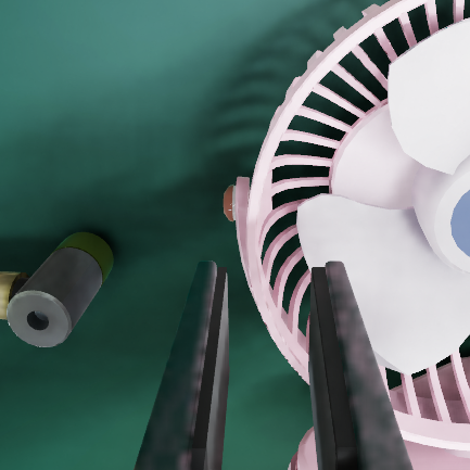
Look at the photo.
Are the gripper and the small hammer at x=87, y=263 aligned to within 3.4 cm? Answer yes or no.
=> no
Gripper tips nearest to point x=70, y=263 or the pink fan at x=403, y=214? Answer in a sentence.
=> Of point x=70, y=263 and the pink fan at x=403, y=214, the manipulator's fingertips sit nearer to the pink fan at x=403, y=214.
How far does the TCP still need to travel forward to reach the level of the small hammer at x=87, y=263? Roughly is fine. Answer in a sentence.
=> Along the gripper's pointing direction, the small hammer at x=87, y=263 lies ahead of the fingertips by 9 cm.
